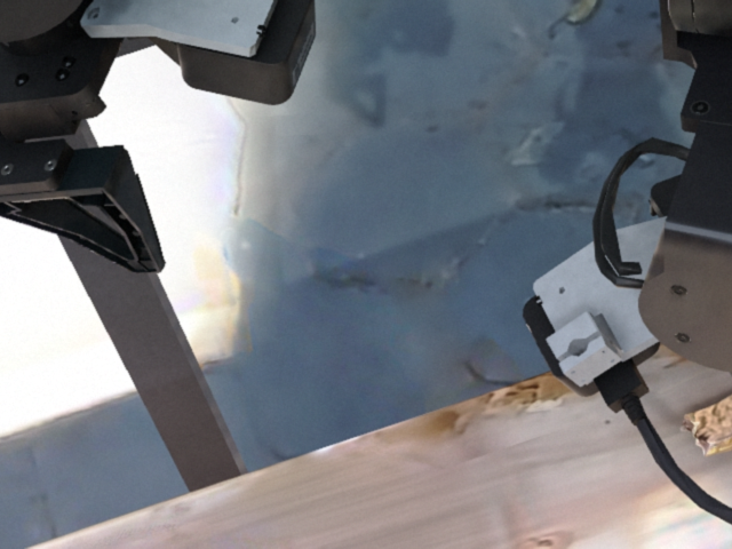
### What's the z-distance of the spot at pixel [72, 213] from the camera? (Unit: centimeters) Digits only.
71.4

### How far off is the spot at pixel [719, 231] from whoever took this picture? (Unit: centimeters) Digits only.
58.1

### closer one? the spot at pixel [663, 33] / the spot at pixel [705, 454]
spot at pixel [663, 33]

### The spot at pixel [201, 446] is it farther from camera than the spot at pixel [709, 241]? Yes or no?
Yes

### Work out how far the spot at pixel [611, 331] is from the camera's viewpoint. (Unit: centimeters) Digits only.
71.2

